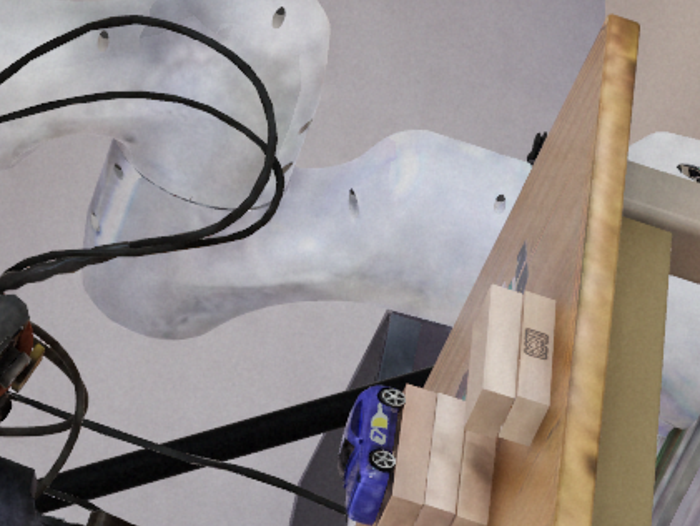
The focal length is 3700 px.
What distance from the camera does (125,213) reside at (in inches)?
87.32

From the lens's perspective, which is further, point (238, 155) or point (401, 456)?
point (238, 155)

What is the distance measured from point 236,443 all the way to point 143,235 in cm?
43.2

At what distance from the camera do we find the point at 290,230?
2.227 metres

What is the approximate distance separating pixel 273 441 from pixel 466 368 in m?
0.834

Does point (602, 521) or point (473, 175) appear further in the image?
point (473, 175)

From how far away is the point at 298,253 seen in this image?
2.220 metres

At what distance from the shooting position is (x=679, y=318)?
2216 millimetres

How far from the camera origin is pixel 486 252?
2209 millimetres

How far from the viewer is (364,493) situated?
5.320 ft

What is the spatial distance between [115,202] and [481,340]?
64.8 cm

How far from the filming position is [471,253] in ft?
7.246

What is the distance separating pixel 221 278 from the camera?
2.226 metres

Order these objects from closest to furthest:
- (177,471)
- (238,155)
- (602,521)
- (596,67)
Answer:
(602,521), (596,67), (238,155), (177,471)

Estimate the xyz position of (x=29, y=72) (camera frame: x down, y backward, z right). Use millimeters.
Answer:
(-112, -2174, -188)

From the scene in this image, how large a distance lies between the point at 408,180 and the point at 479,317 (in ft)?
1.907

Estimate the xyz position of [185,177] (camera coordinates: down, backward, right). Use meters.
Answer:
(-0.051, -2.187, -0.097)
